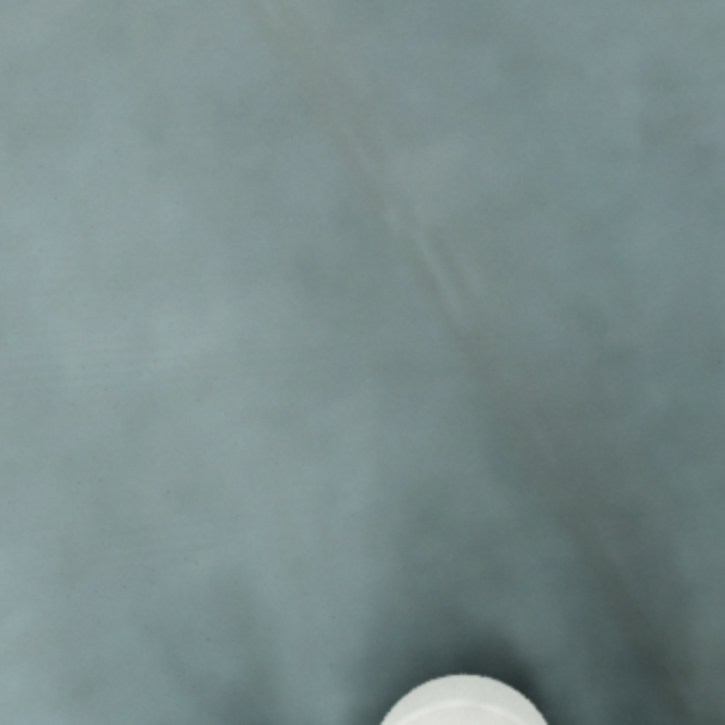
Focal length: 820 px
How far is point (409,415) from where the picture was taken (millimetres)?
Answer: 137 millimetres
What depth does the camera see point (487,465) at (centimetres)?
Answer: 13.4 centimetres
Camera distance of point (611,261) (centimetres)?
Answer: 13.5 centimetres
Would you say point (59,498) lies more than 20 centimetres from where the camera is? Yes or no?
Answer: no
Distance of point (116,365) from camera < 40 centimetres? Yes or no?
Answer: yes
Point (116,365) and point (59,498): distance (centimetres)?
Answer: 2.4 centimetres
